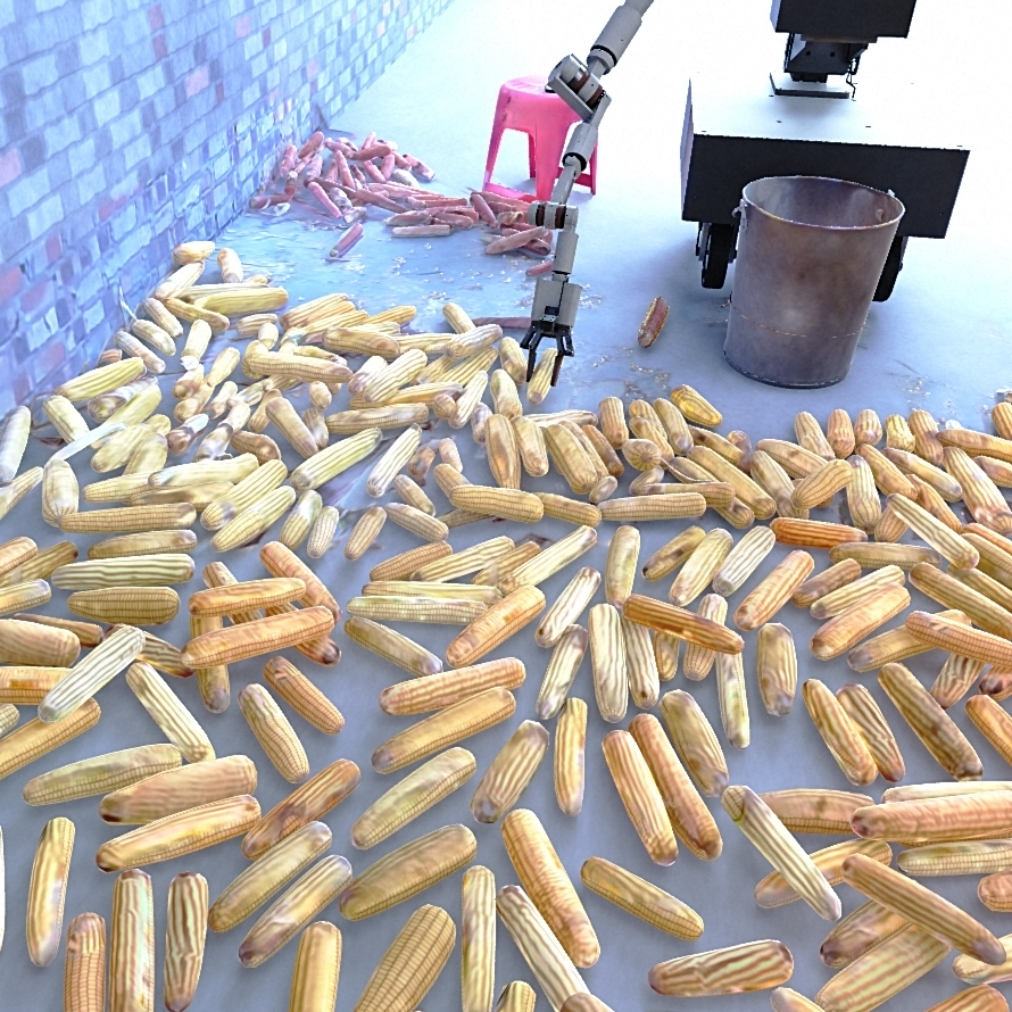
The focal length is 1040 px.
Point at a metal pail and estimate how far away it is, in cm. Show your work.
Position in the image: (819, 293)
Edge pixels: (780, 387), (826, 177)
Size in pixels = sqrt((826 - 780)^2 + (387 - 177)^2) = 215 px
Real size ≈ 44.6 cm
Depth = focal length * real size / size in pixels = 1040 * 44.6 / 215 = 215.7 cm
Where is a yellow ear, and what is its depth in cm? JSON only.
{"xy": [658, 496], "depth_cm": 172.8}
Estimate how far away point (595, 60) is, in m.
2.199
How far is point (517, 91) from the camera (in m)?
2.820
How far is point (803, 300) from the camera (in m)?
2.006
